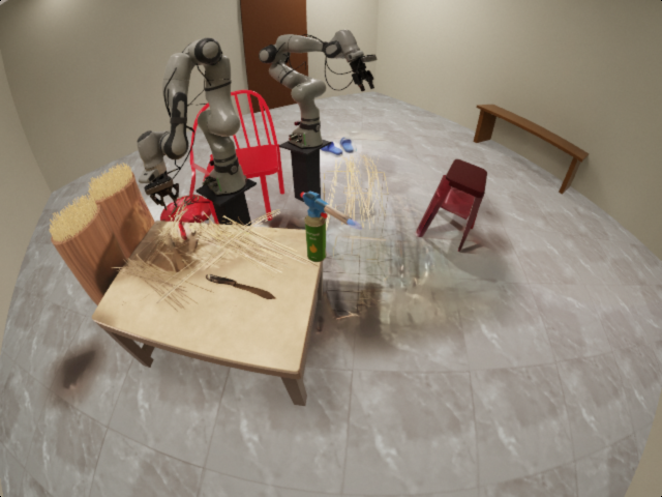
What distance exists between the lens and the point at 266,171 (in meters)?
1.48

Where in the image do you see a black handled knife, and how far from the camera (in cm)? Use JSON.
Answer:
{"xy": [211, 279], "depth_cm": 89.9}

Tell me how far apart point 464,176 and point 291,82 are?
109.8 centimetres

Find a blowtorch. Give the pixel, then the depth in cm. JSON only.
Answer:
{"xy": [316, 203], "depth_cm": 81.0}

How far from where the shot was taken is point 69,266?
850 millimetres

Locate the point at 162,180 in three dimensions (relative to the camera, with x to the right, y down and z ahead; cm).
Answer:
(-65.7, -26.5, 95.8)

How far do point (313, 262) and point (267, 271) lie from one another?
0.16m

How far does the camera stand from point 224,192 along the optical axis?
126.9 cm

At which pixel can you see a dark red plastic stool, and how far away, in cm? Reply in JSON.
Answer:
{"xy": [467, 198], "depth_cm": 160.8}

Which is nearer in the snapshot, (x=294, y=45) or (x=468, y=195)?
(x=294, y=45)

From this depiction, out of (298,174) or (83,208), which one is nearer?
(83,208)

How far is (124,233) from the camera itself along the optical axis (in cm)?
108.2

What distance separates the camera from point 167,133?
92.7cm

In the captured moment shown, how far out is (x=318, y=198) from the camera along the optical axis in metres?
0.82

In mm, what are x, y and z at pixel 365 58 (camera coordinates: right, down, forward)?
(164, -899, 1135)

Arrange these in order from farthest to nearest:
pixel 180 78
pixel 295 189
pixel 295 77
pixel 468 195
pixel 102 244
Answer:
pixel 295 189 > pixel 468 195 > pixel 295 77 > pixel 102 244 > pixel 180 78

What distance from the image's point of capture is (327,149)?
2.45m

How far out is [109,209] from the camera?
0.98 meters

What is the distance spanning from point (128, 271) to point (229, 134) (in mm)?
689

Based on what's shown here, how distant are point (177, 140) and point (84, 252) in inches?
23.43
